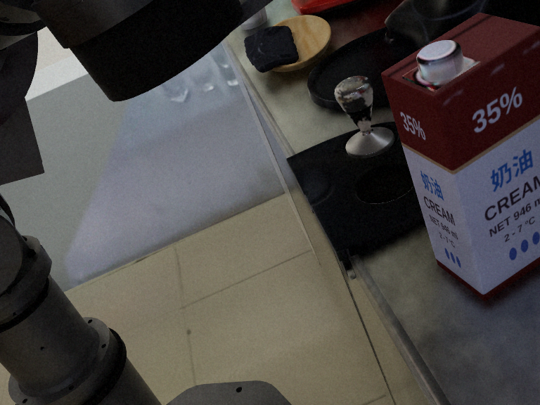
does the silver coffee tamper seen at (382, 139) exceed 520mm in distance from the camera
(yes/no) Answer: Yes.
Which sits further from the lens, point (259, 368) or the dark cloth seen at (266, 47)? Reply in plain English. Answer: Point (259, 368) lies farther out.
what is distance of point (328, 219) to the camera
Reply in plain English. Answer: I'd estimate 650mm.
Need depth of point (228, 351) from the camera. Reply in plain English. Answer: Roughly 1719mm from the viewpoint.
